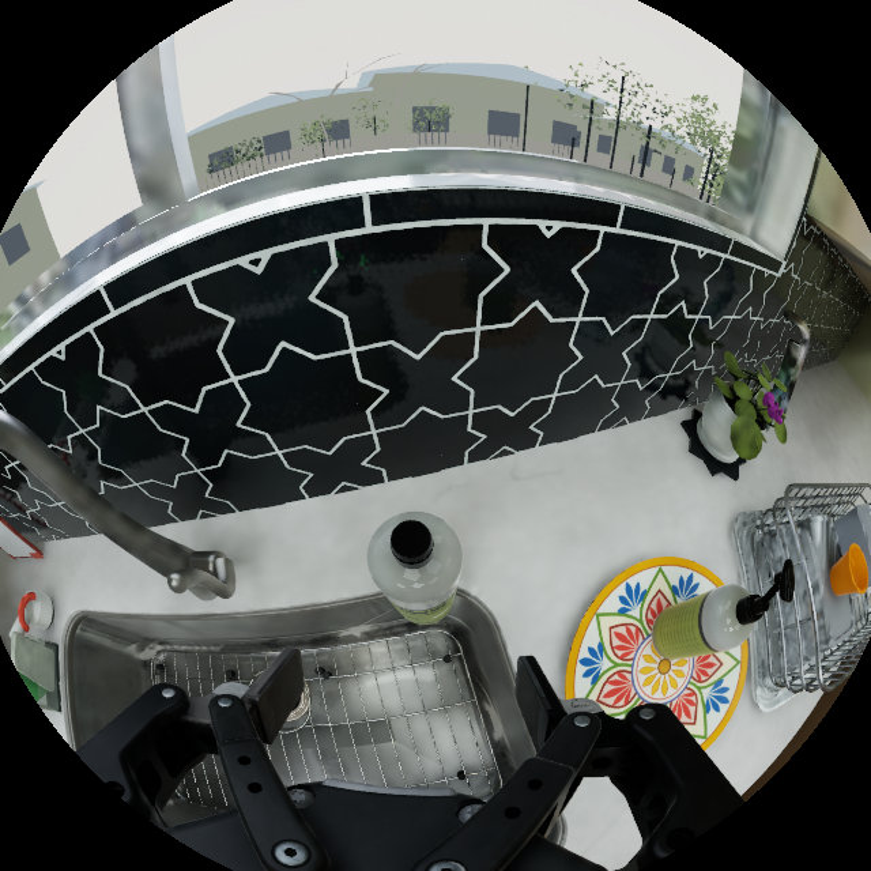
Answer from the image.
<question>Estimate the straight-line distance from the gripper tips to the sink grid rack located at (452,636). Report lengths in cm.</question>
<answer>The sink grid rack located at (452,636) is 45.0 centimeters away.</answer>
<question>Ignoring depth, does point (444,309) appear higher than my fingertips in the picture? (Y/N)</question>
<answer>Y.</answer>
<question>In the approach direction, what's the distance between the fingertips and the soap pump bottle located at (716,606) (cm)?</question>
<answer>8.5 centimeters or so.</answer>
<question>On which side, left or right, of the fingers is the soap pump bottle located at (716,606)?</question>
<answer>Right!</answer>
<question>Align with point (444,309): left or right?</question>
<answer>Easy: right.</answer>
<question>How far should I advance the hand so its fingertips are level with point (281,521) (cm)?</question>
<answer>26.8 centimeters in the pointing direction.</answer>
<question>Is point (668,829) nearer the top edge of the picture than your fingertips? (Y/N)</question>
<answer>N.</answer>
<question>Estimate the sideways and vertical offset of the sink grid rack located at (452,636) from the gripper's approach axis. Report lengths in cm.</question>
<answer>The in-plane displacement from the gripper axis to the sink grid rack located at (452,636) amounts to 4.0 centimeters right and 19.3 centimeters down.</answer>
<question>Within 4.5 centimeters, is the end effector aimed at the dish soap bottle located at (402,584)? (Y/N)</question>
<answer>Y</answer>
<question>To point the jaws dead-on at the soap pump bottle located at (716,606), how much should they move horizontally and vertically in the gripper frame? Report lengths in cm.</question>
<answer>The sideways and vertical offset from the gripper's axis to the soap pump bottle located at (716,606) is 26.5 centimeters right and 4.7 centimeters down.</answer>
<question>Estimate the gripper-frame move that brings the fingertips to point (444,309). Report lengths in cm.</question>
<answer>The TCP reaches point (444,309) after a tool-frame translation of 1.8 centimeters right, 21.2 centimeters up and 10.6 centimeters forward.</answer>
